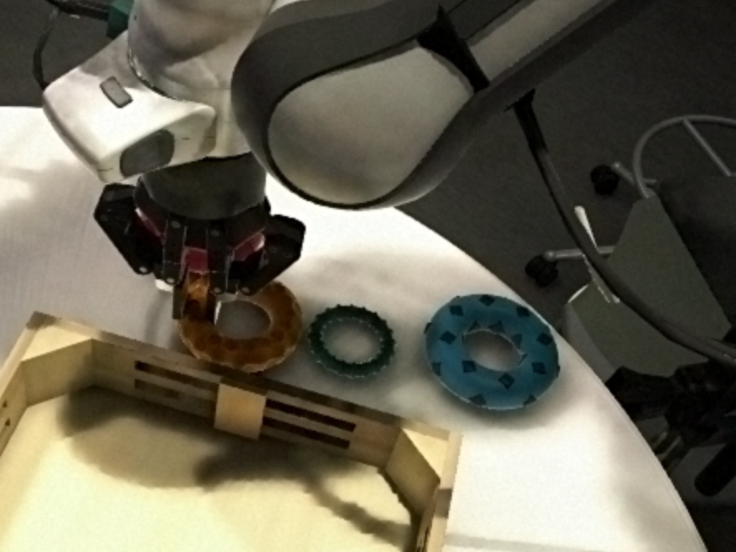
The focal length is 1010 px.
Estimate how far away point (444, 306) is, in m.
0.73
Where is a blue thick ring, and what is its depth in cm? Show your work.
Pixel: (500, 388)
Edge pixels: (444, 304), (539, 399)
Size in pixels = sqrt((539 - 444)^2 + (399 - 304)^2) = 134 px
Physical size ≈ 9.5 cm
Distance = focal length * physical size / size in pixels = 1010 * 9.5 / 134 = 71.6 cm
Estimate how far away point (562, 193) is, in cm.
41.8
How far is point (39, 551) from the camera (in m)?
0.59
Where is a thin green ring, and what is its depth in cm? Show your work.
Pixel: (361, 313)
Edge pixels: (315, 320), (390, 362)
Size in pixels = sqrt((390 - 315)^2 + (362 - 320)^2) = 86 px
Physical size ≈ 6.1 cm
Distance = focal length * physical size / size in pixels = 1010 * 6.1 / 86 = 71.6 cm
